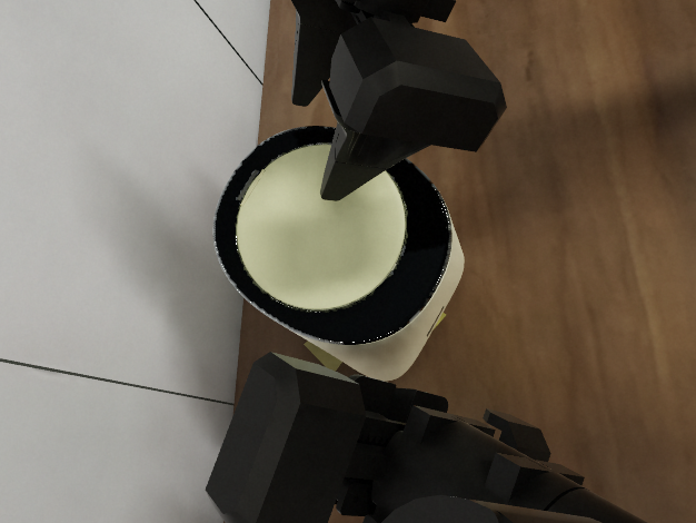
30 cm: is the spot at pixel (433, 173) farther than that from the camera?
yes
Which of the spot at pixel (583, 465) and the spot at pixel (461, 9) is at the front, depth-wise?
the spot at pixel (583, 465)
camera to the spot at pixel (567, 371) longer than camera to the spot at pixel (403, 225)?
yes
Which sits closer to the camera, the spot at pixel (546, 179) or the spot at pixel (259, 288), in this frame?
the spot at pixel (259, 288)
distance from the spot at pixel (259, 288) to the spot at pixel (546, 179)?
29.4 cm
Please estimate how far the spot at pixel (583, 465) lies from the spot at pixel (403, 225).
23.4 cm
